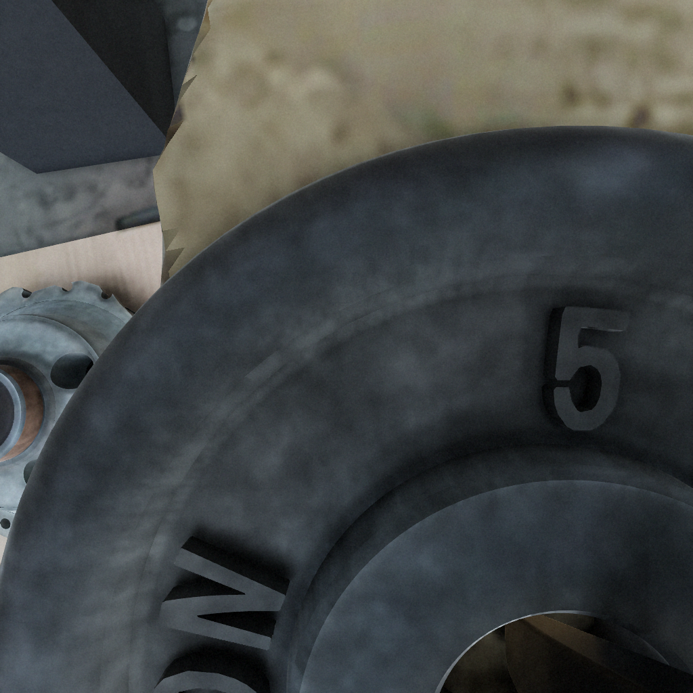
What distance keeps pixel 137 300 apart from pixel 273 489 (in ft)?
1.039

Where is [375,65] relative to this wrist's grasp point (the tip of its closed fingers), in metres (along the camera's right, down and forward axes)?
(0.019, -0.106, 0.001)

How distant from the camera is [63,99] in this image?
0.250 metres

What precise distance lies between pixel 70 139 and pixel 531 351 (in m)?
0.399

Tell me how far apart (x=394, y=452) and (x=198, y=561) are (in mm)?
33

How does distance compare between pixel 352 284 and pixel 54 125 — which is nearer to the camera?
pixel 352 284

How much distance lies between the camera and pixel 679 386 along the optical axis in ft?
0.163

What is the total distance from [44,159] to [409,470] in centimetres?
42.9

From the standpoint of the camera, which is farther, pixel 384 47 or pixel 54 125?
pixel 54 125

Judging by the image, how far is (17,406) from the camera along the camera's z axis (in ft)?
0.673

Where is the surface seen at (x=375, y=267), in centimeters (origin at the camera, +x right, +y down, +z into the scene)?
(0.4, -1.0, 4.4)

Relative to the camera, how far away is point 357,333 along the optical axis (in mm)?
51

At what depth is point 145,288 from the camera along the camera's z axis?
30.6cm

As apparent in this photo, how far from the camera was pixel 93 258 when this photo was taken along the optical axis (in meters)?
0.308

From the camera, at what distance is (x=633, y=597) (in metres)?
0.043

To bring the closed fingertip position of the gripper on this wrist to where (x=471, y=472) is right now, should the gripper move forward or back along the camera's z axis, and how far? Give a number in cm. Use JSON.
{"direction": "back", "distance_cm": 1.6}

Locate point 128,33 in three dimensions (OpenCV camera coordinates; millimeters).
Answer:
(-170, -245, 264)

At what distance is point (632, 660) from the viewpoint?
0.137 ft

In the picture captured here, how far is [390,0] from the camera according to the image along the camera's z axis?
0.207 feet

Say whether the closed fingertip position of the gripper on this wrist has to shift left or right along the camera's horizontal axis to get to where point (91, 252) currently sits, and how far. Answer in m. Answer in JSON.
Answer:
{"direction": "left", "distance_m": 0.220}

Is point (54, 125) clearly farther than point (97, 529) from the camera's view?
Yes

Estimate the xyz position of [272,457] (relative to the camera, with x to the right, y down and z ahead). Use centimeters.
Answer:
(-1.1, 1.7, 5.2)

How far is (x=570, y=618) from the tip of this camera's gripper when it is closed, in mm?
57

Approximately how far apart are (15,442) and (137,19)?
13.36 inches

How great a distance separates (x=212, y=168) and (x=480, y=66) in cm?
5.4
